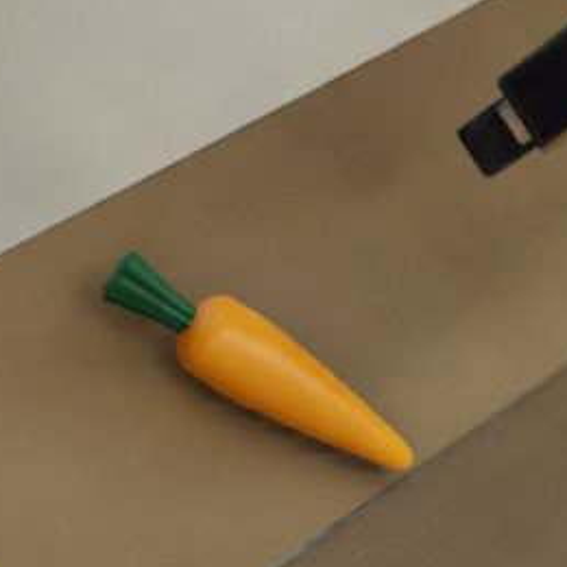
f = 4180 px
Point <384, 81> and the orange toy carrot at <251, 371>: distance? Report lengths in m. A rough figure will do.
0.2 meters

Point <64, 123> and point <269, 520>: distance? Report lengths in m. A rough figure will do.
1.5 meters

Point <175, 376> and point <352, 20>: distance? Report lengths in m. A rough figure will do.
1.7 meters

